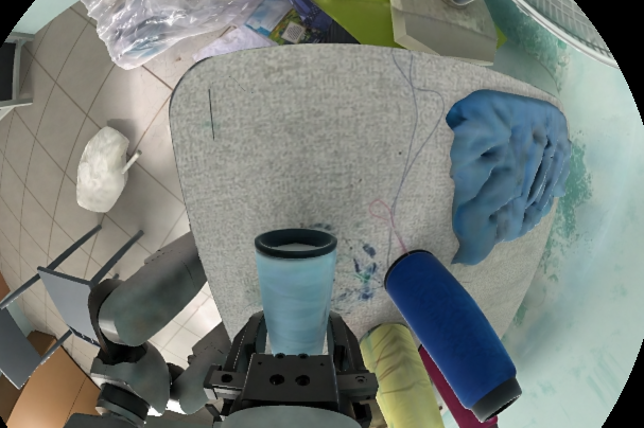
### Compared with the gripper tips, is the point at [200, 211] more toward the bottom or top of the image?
top

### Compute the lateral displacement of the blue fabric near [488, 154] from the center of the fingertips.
right 18.2 centimetres

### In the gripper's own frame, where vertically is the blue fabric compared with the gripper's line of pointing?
up 13.0 centimetres

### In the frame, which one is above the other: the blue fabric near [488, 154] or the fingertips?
the blue fabric near [488, 154]

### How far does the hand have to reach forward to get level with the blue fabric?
3.9 centimetres

